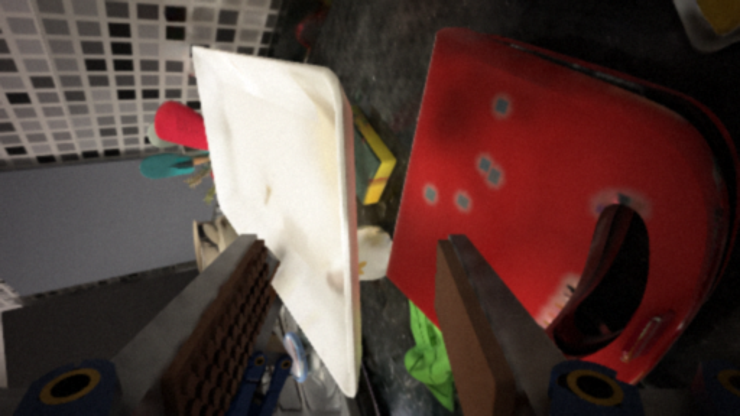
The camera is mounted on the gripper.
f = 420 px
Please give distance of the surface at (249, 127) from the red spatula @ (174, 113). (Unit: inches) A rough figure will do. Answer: I get 14 inches.
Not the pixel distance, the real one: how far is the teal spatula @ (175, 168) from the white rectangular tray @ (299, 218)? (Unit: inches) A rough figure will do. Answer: Close to 20 inches.
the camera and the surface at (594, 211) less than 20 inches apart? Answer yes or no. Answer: Yes.
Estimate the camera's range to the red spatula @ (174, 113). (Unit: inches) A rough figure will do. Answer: It's about 22 inches away.
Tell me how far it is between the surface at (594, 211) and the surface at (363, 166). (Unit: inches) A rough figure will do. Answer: Roughly 12 inches.
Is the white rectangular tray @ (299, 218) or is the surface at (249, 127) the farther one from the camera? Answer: The surface at (249, 127).
